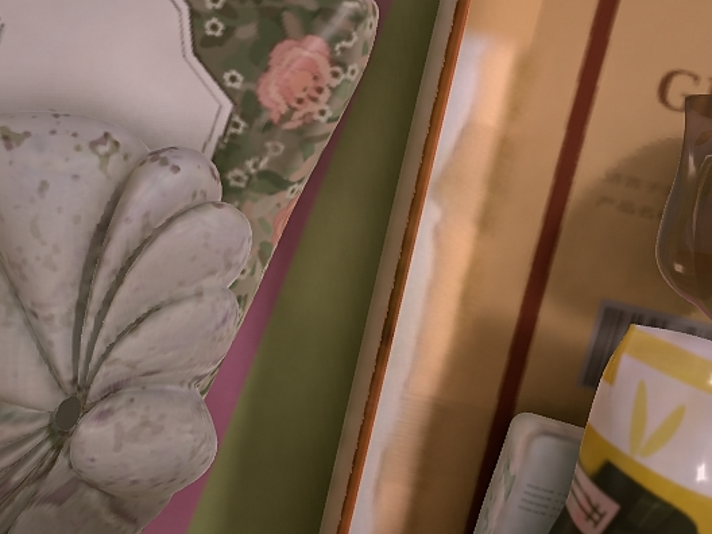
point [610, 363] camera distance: 187 mm
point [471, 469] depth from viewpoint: 226 mm
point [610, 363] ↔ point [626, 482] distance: 27 mm
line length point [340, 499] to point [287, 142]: 93 mm
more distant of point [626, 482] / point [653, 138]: Point [653, 138]
